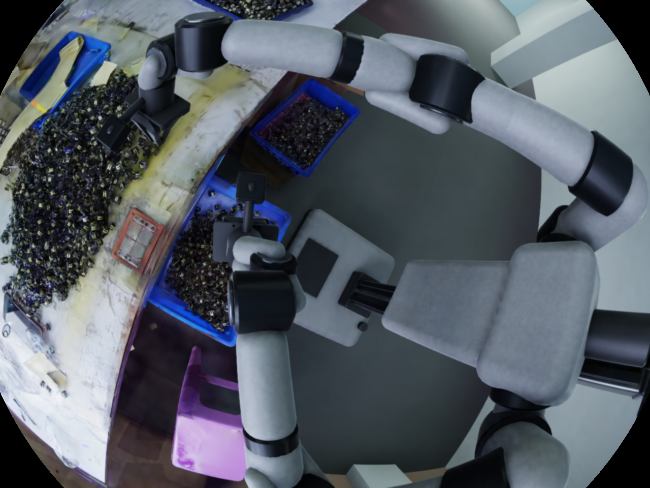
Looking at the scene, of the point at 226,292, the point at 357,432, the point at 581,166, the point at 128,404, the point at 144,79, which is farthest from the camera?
the point at 357,432

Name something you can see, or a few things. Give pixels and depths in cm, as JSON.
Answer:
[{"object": "small paper scrap", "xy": [106, 73], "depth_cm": 27.4}, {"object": "purple stool", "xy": [212, 453], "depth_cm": 55.7}, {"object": "blue bin", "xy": [313, 87], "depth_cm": 79.5}, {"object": "test plate", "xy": [141, 235], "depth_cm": 34.0}]

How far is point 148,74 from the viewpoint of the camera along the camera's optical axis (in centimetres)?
18.7

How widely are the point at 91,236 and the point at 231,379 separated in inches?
40.50

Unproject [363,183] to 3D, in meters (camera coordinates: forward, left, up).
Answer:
(1.313, -0.210, 0.330)

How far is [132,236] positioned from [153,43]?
0.307 m

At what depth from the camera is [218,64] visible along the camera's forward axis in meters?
0.196

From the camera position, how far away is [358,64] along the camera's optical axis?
0.682 ft

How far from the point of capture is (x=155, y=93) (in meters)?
0.234

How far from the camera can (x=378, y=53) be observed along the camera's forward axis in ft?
0.660

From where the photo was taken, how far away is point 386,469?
4.038 ft

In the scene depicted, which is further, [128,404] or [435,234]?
[435,234]

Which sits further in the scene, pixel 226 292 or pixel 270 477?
pixel 226 292

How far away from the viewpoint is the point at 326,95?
80.7 centimetres

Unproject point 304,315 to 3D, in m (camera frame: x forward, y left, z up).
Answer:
(0.971, 0.084, -0.290)

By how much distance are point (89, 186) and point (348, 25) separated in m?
2.001

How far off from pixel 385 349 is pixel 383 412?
0.479 meters

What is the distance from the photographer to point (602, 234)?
163mm
